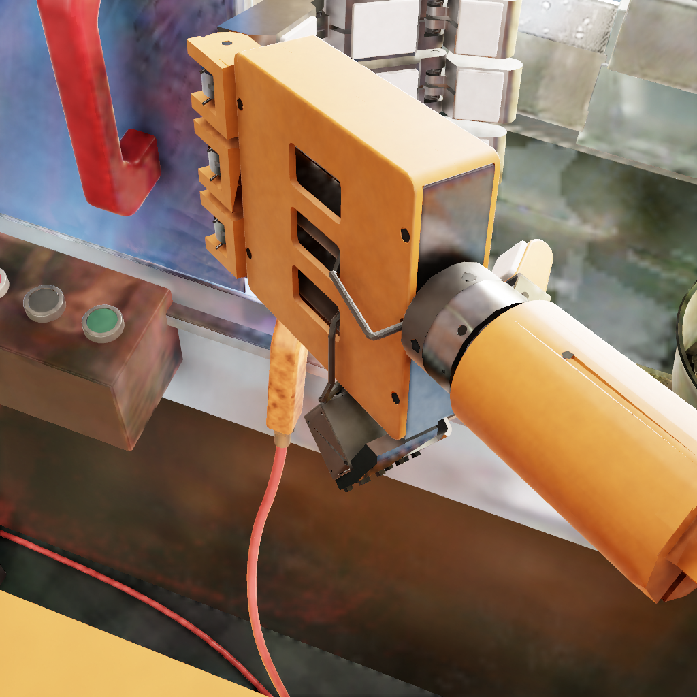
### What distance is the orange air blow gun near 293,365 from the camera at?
Somewhere near 677 mm.

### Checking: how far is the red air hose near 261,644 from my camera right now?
Looks like 944 mm.

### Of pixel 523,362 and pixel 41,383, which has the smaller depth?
pixel 523,362

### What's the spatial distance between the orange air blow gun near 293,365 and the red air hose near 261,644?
Approximately 386 mm.

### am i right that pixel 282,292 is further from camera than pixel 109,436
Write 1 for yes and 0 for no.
0

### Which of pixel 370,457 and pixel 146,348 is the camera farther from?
Pixel 146,348, by depth.

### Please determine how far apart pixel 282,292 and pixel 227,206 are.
roughly 46 mm

